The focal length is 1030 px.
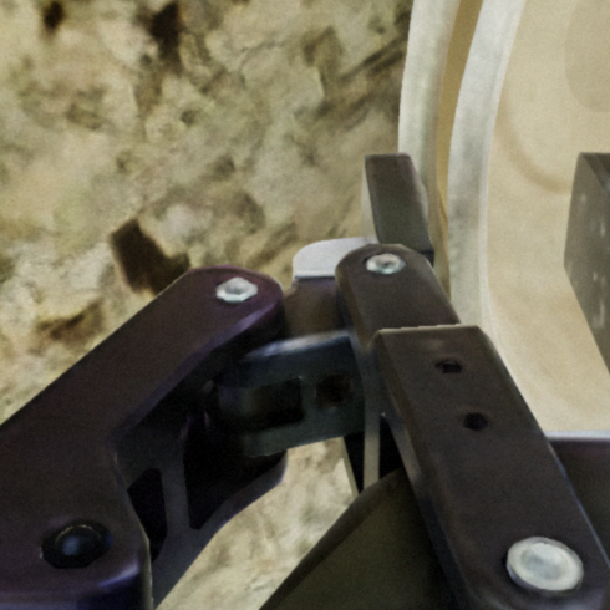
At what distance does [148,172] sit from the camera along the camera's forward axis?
236mm

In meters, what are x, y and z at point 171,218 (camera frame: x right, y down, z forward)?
(-0.032, -0.020, 0.244)

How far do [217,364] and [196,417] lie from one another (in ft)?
0.070

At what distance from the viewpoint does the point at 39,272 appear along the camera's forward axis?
0.234 meters

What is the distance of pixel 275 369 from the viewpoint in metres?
0.122

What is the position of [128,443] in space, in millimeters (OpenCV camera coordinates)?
(-17, 13, 99)

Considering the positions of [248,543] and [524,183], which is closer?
[524,183]

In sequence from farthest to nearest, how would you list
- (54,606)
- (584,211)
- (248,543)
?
1. (248,543)
2. (584,211)
3. (54,606)

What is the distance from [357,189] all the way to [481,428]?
180mm

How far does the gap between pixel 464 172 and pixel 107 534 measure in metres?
0.109

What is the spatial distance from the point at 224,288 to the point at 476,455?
0.045 m

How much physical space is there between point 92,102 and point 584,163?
0.109 metres

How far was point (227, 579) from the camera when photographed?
0.313m

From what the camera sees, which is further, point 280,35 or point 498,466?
point 280,35

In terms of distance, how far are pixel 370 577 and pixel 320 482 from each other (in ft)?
0.759

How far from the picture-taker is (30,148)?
220 millimetres

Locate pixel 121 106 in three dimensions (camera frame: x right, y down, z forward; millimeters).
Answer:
(-40, -43, 225)

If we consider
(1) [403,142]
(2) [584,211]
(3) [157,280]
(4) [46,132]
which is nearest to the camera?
(2) [584,211]

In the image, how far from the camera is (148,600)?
86mm

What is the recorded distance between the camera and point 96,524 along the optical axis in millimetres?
86

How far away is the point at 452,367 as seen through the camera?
10.0 cm

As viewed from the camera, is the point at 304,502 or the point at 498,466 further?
the point at 304,502

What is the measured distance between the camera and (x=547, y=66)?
0.256 metres
